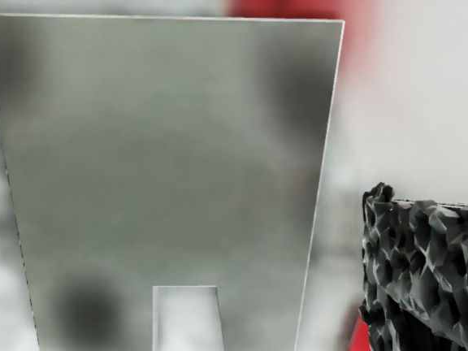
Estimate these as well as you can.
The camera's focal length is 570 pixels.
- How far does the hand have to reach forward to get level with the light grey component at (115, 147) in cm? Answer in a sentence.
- Looking down the gripper's axis, the fingertips are behind the light grey component at (115, 147) by 0.6 centimeters.
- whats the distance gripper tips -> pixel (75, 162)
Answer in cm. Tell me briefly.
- Right now, pixel (75, 162) is 1.9 centimeters from the gripper tips.
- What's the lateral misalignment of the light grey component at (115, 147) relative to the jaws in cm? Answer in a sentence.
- I need to move sideways to line up with the light grey component at (115, 147), and the move is 0.8 centimeters to the left.
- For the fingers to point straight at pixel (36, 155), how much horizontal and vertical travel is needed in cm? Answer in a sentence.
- In the plane at right angles to the fingers, the tool must move to align with pixel (36, 155) by 2.1 centimeters to the left and 1.2 centimeters up.
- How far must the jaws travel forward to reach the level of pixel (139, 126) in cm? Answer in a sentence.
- Ignoring sideways offset, pixel (139, 126) is ahead of the fingertips along the gripper's pointing direction by 0.6 centimeters.
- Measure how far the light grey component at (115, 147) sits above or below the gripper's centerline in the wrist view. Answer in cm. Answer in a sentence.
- In the tool frame, the light grey component at (115, 147)'s up/down displacement from the approach line is 1.3 centimeters up.
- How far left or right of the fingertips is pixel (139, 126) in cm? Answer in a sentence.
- Laterally, pixel (139, 126) lies away from the gripper tips by 0.4 centimeters to the left.
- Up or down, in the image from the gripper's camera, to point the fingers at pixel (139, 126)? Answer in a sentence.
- In this camera frame, the fingers aim at pixel (139, 126) once they move up.
